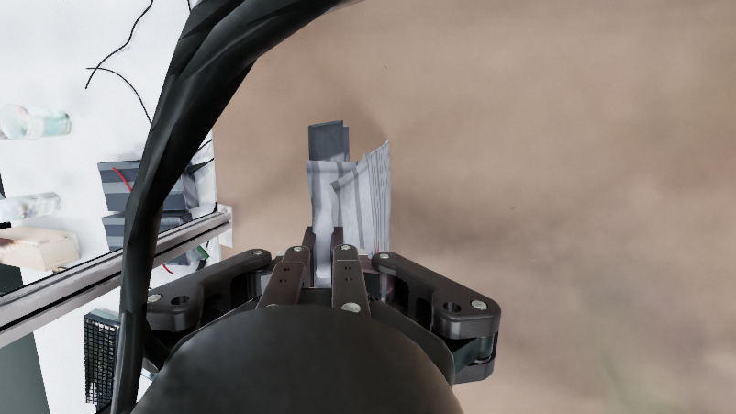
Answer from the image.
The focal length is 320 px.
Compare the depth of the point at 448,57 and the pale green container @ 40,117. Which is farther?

the pale green container @ 40,117

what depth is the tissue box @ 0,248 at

77.9 centimetres

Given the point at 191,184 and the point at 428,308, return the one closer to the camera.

the point at 428,308

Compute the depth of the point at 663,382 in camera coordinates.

66.1 centimetres

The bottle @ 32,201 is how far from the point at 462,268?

107.6 centimetres

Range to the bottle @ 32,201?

75.9 centimetres

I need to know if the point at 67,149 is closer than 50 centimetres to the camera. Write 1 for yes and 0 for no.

0

